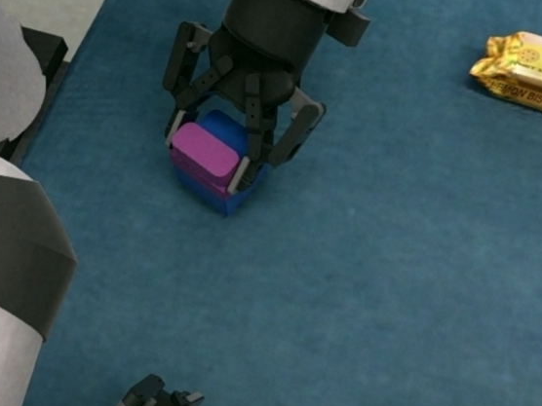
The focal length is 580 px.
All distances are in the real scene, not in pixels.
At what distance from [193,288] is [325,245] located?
126mm

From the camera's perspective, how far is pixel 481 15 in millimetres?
649

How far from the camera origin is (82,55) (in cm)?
62.0

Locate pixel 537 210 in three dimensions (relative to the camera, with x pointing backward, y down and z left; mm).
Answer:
(-557, 8, -256)

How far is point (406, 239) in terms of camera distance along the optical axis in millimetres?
544

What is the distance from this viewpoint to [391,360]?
50.0 cm

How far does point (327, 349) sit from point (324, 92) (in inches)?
10.29

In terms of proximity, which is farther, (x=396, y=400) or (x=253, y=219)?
(x=253, y=219)

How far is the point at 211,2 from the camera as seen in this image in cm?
65.0

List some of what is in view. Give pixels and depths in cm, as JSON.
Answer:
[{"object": "pink toy block", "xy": [198, 151], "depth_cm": 48.8}]

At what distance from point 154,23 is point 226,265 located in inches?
11.23

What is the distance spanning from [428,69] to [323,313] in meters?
0.287

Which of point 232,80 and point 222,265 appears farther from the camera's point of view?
point 222,265

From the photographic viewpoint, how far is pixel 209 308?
0.516m

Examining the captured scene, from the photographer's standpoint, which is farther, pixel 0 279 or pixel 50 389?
pixel 50 389

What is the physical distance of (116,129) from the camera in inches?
23.04

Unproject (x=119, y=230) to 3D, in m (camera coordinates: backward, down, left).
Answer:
(-0.544, 0.025, 0.140)

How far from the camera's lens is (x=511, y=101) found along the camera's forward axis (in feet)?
1.984
